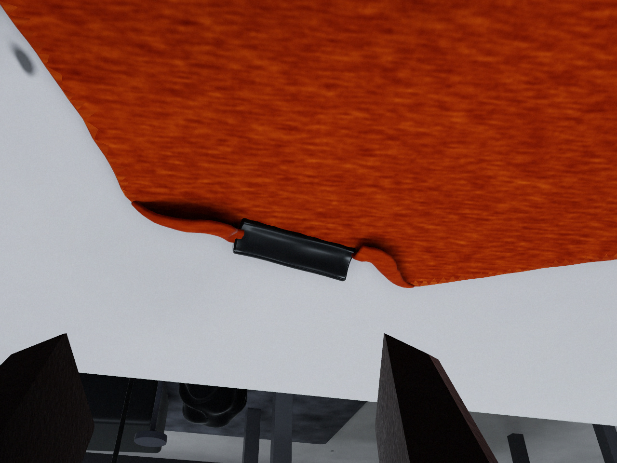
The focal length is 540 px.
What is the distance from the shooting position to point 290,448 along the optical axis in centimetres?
172.6

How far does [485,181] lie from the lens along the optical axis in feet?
0.620

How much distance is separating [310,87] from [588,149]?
3.73 inches

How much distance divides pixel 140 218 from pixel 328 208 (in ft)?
0.240

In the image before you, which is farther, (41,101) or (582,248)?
(582,248)

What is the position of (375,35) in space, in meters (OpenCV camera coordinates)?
(0.018, -0.053, 0.145)

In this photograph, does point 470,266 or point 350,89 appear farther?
point 470,266

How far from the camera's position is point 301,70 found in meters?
0.153

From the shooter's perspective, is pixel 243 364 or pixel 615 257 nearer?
pixel 615 257

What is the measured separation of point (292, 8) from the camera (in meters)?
0.139

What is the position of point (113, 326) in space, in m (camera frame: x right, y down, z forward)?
(-0.100, 0.049, 0.277)

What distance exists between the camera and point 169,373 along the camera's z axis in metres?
0.323

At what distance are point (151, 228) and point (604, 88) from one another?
0.165 metres

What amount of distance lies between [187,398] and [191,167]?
5.934 ft

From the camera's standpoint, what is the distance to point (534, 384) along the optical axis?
1.101 feet

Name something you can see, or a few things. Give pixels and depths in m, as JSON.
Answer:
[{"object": "stand pole", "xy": [123, 423], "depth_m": 1.500}]

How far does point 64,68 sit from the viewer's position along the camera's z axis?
153mm

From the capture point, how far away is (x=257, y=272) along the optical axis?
0.782 ft
